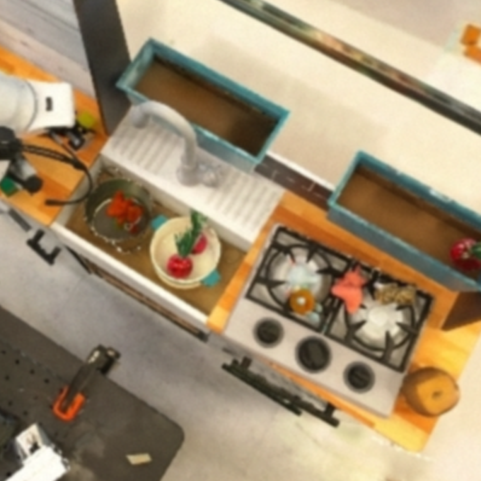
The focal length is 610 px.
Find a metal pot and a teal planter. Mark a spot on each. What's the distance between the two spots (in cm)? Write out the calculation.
Metal pot: at (92, 217), depth ≈ 118.0 cm
Teal planter: at (159, 74), depth ≈ 101.5 cm
Offset in the image plane ≈ 27.0 cm
Depth offset = 118.0 - 101.5 = 16.5 cm
Distance = √(offset in the image plane² + depth offset²) = √(27.0² + 16.5²) = 31.6 cm
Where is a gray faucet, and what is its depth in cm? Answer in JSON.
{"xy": [169, 115], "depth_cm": 89.8}
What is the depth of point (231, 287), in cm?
104.7
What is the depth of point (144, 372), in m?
1.57
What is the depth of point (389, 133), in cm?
173.1
